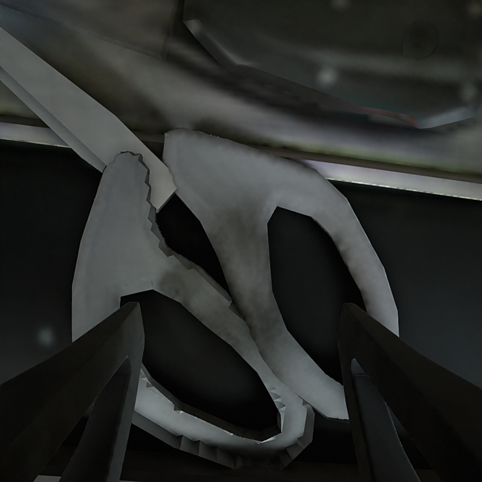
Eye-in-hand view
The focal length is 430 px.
which way to nudge the arm for the point at column 367, row 301, left or right
Reply in plain English.
Right, that's it.
Which direction and how far sideways to align the fingertips with the scissors at column 116, row 219? Round it. Reply in plain English.
Approximately 4 centimetres left.
what correction lines the end effector up with the point at column 13, row 188? horizontal and vertical
Round it. Reply in plain English.
Go 8 centimetres left and 2 centimetres up.
Looking through the gripper camera, what's the vertical distance between the gripper's aim line and the scissors at column 116, row 219? Round it. Reply in plain English.
Approximately 2 centimetres up.
